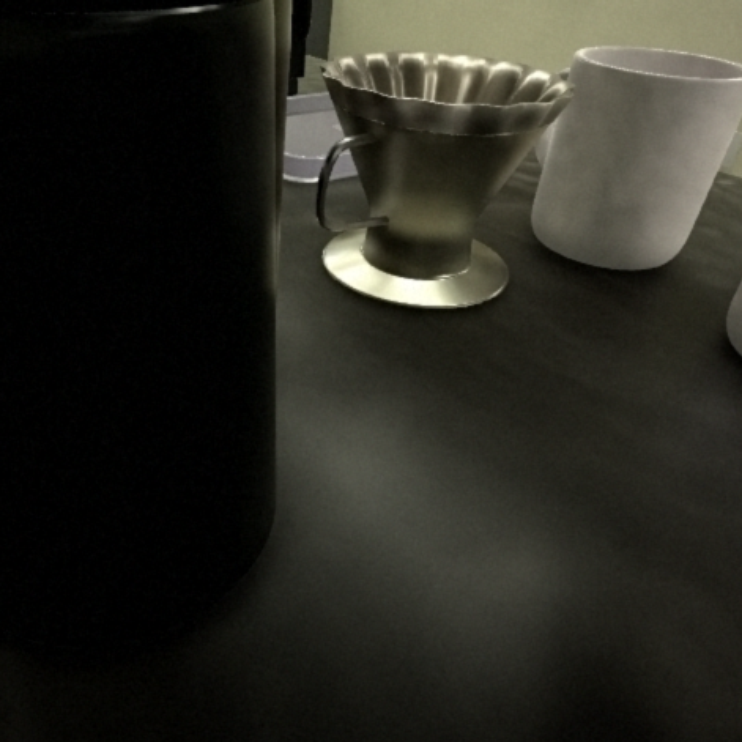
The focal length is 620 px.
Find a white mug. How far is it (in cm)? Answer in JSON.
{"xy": [624, 153], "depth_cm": 27.5}
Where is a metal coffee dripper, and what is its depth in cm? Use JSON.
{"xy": [418, 137], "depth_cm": 22.7}
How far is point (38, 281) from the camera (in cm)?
8.5
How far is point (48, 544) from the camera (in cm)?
11.7
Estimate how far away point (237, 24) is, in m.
0.086
